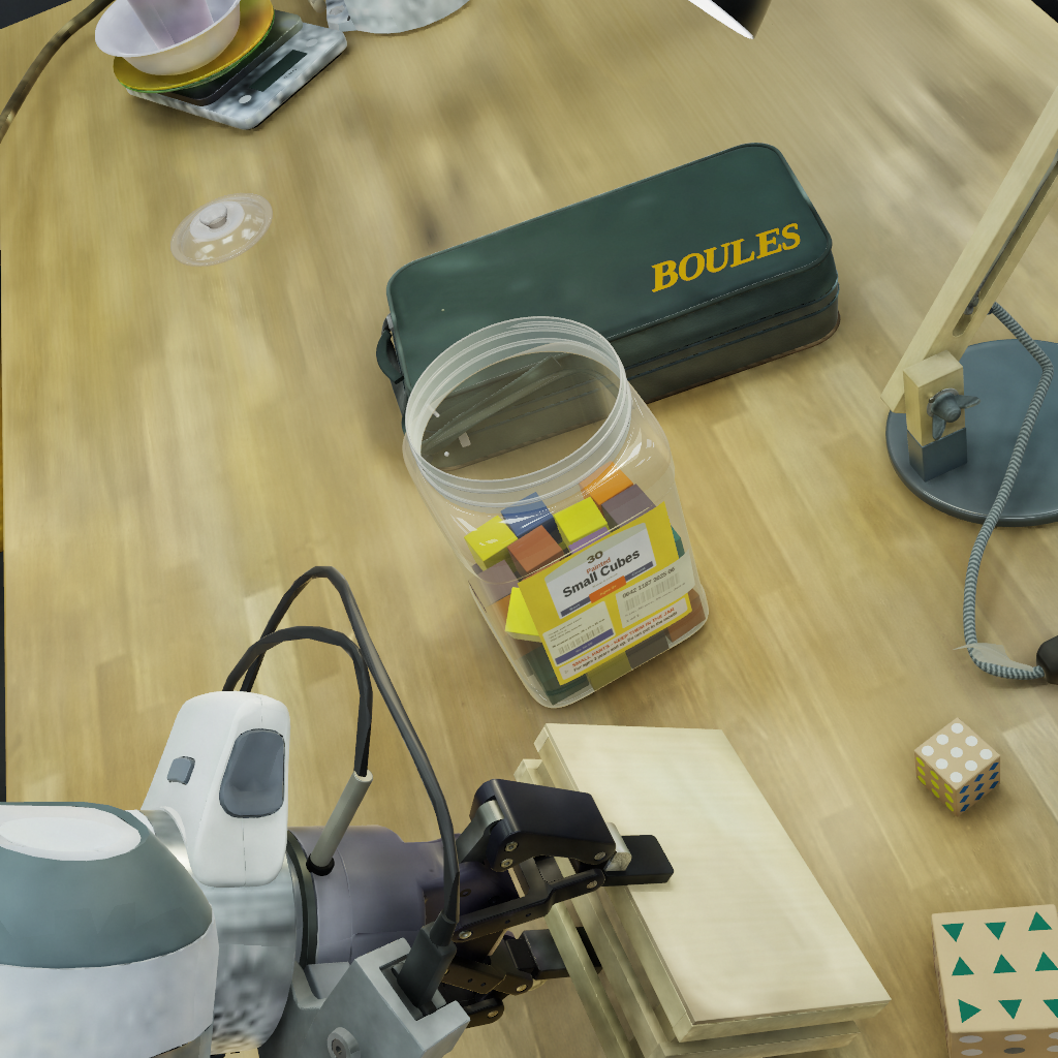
[INFO] length estimate for the clear jar located at (502, 422): 21.3 cm
[INFO] the clear jar located at (502, 422) z distance from camera: 76.8 cm
[INFO] width across the clear jar located at (502, 422): 12.1 cm
[INFO] true distance the clear lid located at (225, 238) to the clear jar located at (502, 422): 49.0 cm
